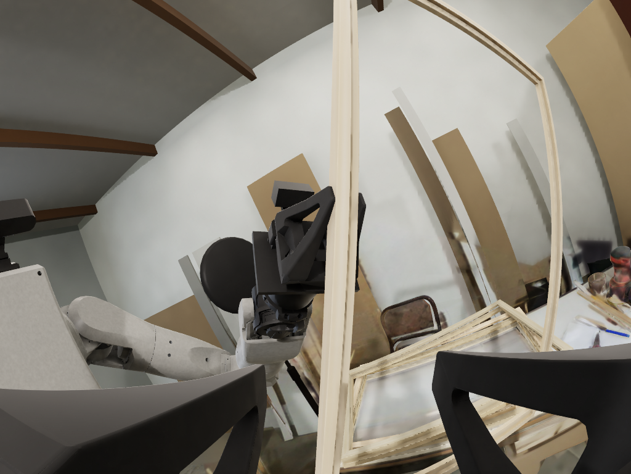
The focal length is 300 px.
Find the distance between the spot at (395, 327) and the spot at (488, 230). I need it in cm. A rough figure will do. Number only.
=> 88
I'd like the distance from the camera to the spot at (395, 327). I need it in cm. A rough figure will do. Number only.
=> 187
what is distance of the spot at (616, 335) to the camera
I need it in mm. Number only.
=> 467
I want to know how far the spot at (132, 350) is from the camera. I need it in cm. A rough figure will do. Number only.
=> 49
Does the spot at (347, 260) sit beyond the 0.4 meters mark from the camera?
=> Nope.
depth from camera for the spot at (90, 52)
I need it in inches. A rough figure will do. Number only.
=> 44
